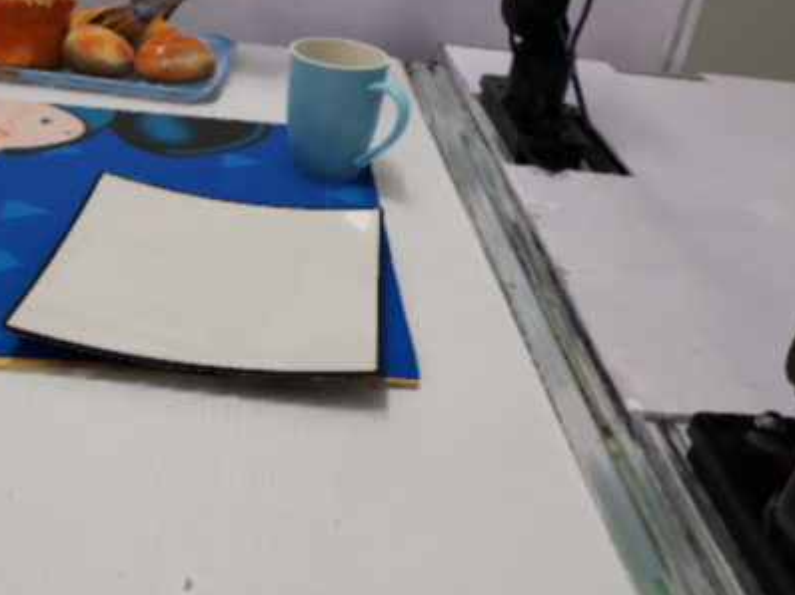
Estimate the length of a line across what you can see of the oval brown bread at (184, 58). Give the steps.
Real span ≈ 8.2 cm
Edges: (133, 58), (213, 58)
Span in the image = 213 - 133 = 80 px
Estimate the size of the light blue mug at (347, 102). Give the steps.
Real span ≈ 12.1 cm
Edges: (347, 39), (347, 179)
Span in the image = 179 - 39 = 140 px
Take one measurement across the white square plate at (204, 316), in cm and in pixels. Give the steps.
Real span ≈ 21.8 cm
Edges: (48, 257), (383, 301)
Span in the image = sqrt((383 - 48)^2 + (301 - 257)^2) = 338 px
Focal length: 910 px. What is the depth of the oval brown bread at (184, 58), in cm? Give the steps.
Depth = focal length * real span / span in the image = 910 * 8.2 / 80 = 93.3 cm
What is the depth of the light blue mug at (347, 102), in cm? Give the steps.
Depth = focal length * real span / span in the image = 910 * 12.1 / 140 = 78.7 cm
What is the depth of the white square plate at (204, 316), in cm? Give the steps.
Depth = focal length * real span / span in the image = 910 * 21.8 / 338 = 58.7 cm
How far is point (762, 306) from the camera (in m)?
0.676
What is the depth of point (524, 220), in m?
0.821
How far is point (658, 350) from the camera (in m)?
0.605
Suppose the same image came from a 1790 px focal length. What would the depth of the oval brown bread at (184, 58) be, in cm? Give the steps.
Depth = focal length * real span / span in the image = 1790 * 8.2 / 80 = 183.5 cm
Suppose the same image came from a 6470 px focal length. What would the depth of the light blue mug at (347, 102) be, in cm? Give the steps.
Depth = focal length * real span / span in the image = 6470 * 12.1 / 140 = 559.2 cm
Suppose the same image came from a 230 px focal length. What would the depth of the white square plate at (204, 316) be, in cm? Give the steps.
Depth = focal length * real span / span in the image = 230 * 21.8 / 338 = 14.8 cm
